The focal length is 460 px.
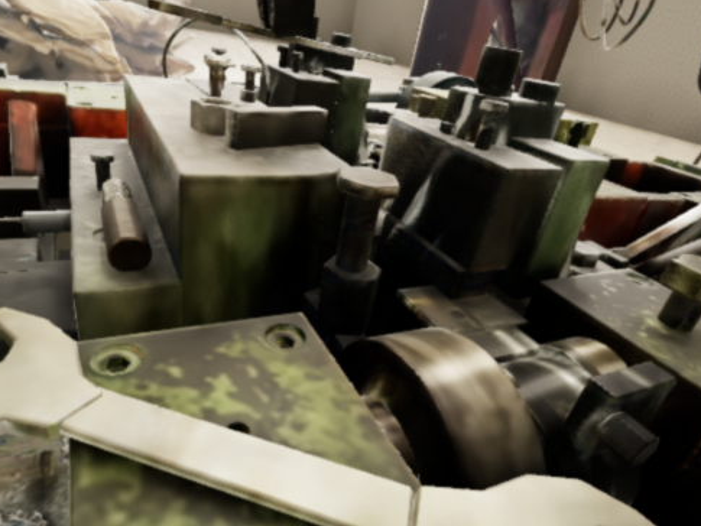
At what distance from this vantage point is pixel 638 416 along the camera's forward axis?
0.626 ft

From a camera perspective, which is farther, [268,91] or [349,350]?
[268,91]

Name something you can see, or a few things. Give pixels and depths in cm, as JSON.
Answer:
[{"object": "dark metal cylinder", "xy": [126, 249], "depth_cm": 23.0}]

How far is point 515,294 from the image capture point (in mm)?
291

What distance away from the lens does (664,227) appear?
50.7 cm

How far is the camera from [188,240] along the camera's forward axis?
0.23 metres

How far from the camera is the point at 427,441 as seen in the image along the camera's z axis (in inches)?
6.41

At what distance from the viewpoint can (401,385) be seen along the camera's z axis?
6.86 inches

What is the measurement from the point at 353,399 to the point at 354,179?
0.10 m

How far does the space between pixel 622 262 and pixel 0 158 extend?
601 mm

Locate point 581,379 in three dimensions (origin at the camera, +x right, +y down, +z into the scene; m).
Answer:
(0.104, 0.053, 0.215)

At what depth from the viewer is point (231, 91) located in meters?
0.42

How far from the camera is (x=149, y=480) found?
0.12 meters

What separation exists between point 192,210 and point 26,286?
182 millimetres

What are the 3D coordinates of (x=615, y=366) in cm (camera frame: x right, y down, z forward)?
(12.8, 5.1, 23.2)

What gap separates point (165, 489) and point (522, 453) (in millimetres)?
117

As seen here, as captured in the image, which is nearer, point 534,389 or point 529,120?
point 534,389
